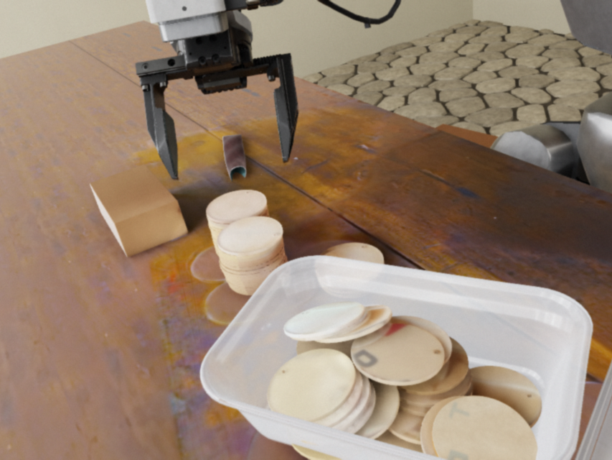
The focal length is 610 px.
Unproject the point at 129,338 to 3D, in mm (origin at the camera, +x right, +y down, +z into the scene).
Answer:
(-121, 74, 416)

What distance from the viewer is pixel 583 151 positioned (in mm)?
572

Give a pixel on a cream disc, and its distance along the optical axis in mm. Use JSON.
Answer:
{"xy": [324, 392], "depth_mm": 310}

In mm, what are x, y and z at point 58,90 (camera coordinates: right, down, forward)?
(-406, -229, 999)

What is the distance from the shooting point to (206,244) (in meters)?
0.51

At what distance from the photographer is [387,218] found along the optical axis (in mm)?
500

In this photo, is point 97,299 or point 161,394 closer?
point 161,394

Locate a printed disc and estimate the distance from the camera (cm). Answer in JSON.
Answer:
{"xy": [392, 354], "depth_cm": 32.2}

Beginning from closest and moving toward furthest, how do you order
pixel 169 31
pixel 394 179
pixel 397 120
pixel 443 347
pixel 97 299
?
pixel 443 347
pixel 169 31
pixel 97 299
pixel 394 179
pixel 397 120

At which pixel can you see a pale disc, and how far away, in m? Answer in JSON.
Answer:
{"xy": [305, 322], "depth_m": 0.356}

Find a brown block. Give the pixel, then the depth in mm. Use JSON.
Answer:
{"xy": [130, 217], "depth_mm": 503}

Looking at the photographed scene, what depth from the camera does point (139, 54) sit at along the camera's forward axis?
1.12 m

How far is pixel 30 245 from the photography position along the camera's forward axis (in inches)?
21.78

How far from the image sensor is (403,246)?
462 millimetres

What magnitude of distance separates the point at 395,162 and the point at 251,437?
0.33m

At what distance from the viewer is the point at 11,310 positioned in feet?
1.53

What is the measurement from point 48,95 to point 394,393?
866 millimetres

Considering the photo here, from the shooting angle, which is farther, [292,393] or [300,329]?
[300,329]

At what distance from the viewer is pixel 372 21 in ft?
2.12

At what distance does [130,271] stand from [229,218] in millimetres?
99

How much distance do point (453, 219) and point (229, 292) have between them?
18.5 centimetres
